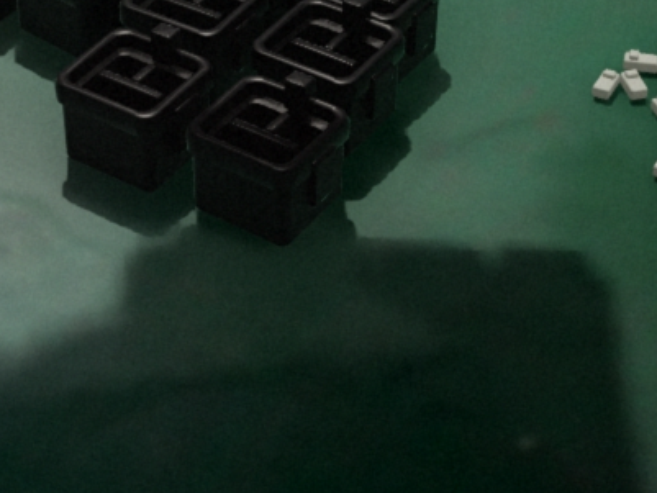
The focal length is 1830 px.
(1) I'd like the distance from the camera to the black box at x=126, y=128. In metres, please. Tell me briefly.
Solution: The black box at x=126, y=128 sits about 0.426 m away.
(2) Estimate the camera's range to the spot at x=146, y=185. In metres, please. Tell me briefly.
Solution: Approximately 0.437 m.
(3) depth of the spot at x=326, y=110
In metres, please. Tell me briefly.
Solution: Maybe 0.426 m.
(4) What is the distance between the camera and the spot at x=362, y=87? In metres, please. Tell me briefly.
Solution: Somewhere near 0.438 m.
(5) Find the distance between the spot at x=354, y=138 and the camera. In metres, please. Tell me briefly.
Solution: Around 0.448 m.
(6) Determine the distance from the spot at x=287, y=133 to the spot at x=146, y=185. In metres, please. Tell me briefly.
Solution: The distance is about 0.037 m.
